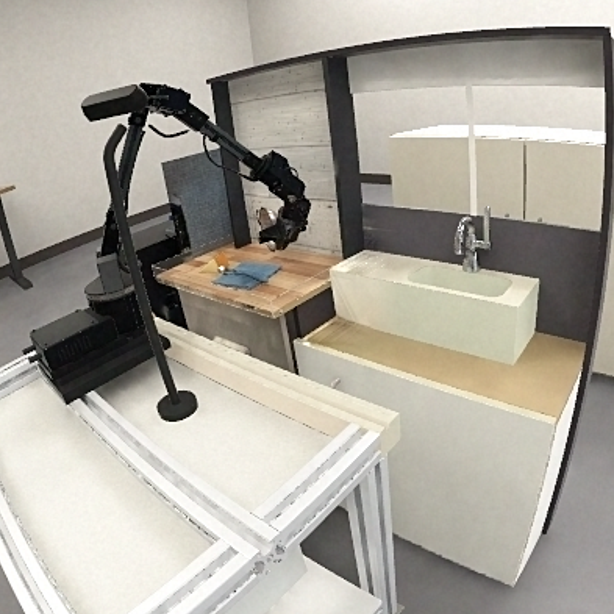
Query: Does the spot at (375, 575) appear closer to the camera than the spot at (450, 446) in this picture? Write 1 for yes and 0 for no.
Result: 1
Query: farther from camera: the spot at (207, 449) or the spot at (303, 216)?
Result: the spot at (303, 216)
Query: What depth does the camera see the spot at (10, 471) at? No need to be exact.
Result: around 52 cm
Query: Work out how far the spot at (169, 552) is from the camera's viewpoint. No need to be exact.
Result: around 40 cm
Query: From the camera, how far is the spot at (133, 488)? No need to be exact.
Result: around 48 cm
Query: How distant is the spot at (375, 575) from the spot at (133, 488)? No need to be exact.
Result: around 34 cm
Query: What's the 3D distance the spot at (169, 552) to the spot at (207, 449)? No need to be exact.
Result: around 15 cm
